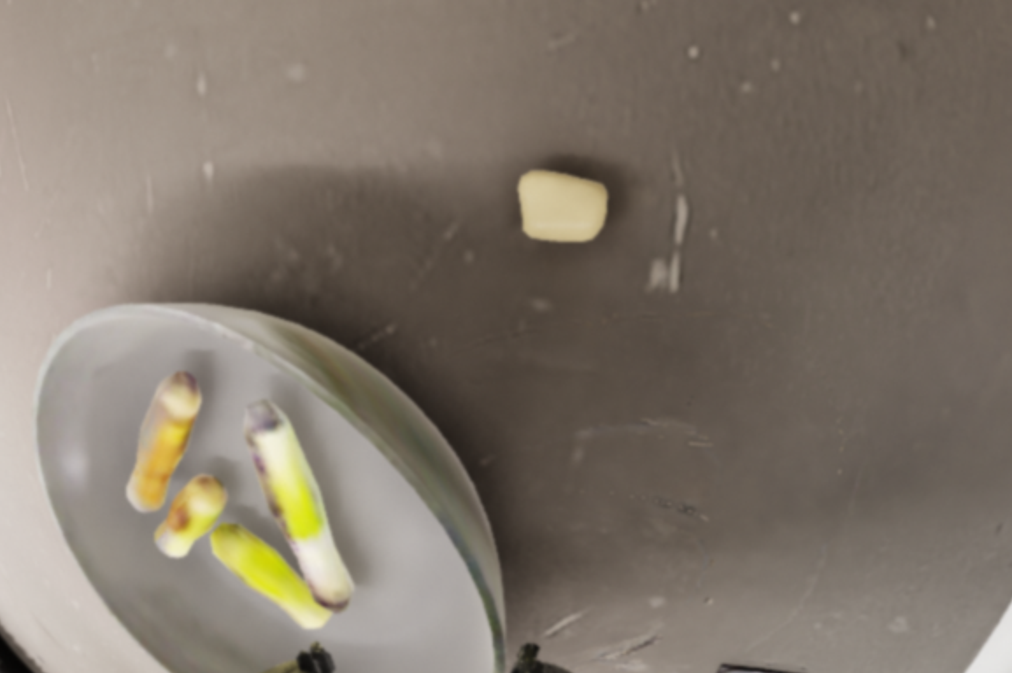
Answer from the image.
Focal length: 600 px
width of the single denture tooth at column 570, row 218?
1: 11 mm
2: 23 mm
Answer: 1
